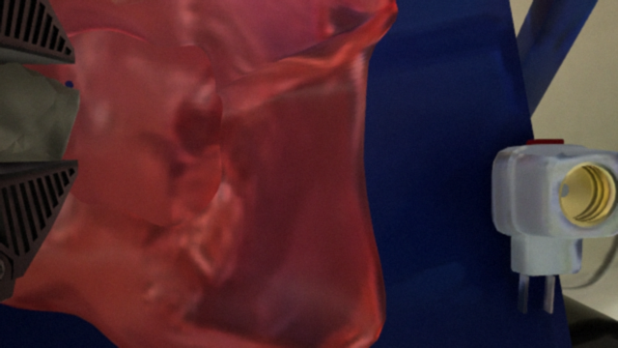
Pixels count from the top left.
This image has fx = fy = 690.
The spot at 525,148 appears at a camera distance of 30.0 cm.
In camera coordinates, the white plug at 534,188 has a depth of 28.4 cm.
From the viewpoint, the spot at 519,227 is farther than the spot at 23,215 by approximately 13.1 cm.
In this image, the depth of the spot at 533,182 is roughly 28.4 cm.
